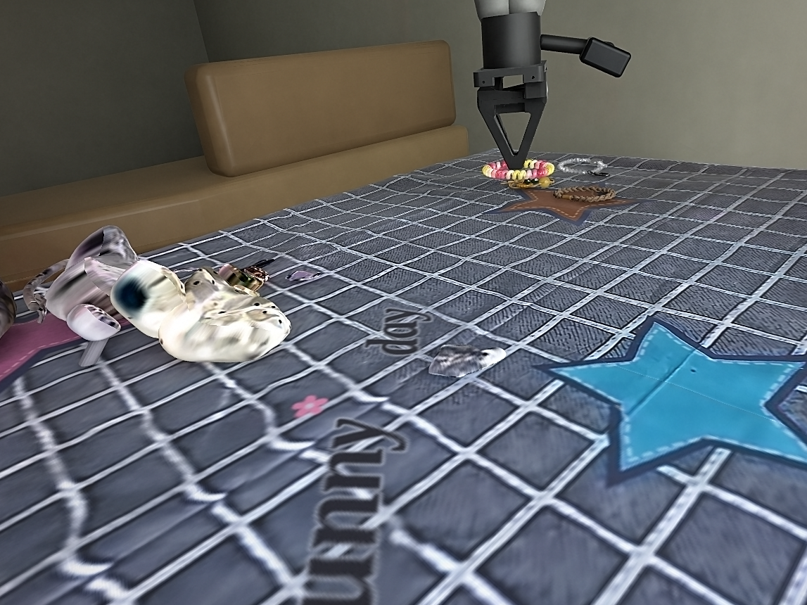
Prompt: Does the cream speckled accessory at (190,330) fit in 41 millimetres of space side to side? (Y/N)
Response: N

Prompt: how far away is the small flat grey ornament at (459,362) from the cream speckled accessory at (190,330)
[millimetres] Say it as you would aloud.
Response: One hundred sixty-one millimetres

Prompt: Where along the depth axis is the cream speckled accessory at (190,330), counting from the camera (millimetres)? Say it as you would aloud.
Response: Three hundred seventeen millimetres

